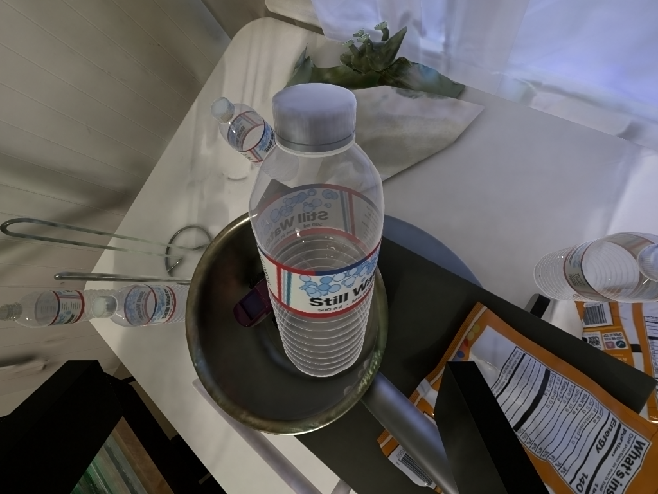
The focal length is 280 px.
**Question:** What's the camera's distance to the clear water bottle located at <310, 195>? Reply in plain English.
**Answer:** Roughly 101 mm.

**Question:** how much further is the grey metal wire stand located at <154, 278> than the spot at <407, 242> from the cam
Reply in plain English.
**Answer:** Roughly 162 mm farther from the camera.

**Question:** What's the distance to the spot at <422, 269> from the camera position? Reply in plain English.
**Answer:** Close to 246 mm.

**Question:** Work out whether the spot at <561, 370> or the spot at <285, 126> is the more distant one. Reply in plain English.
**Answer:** The spot at <561, 370> is farther.

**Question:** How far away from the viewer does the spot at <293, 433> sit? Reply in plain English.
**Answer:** It's about 177 mm away.

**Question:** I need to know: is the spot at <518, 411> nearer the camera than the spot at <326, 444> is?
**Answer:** Yes.

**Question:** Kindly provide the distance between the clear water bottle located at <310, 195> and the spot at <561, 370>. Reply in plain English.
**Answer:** Estimated: 208 mm.

